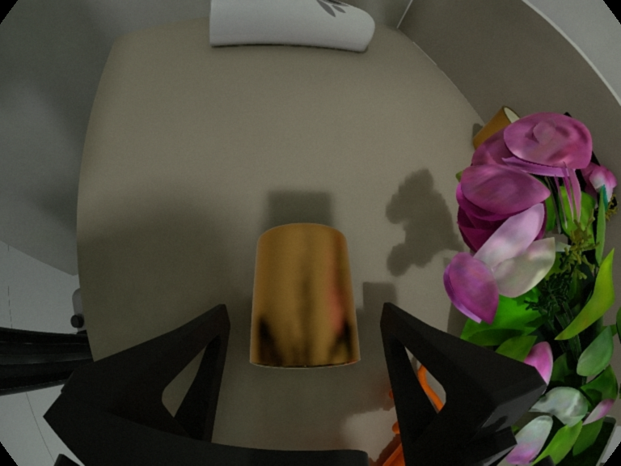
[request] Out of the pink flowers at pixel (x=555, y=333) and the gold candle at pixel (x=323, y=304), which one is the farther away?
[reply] The pink flowers
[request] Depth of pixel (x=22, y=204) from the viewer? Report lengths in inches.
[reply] 12.7 in
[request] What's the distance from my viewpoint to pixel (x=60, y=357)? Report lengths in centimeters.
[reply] 26.8 cm
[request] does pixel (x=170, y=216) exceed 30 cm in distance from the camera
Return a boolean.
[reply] False
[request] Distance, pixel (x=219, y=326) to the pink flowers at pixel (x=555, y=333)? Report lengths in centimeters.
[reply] 25.0 cm
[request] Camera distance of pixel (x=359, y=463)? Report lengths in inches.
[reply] 1.2 in
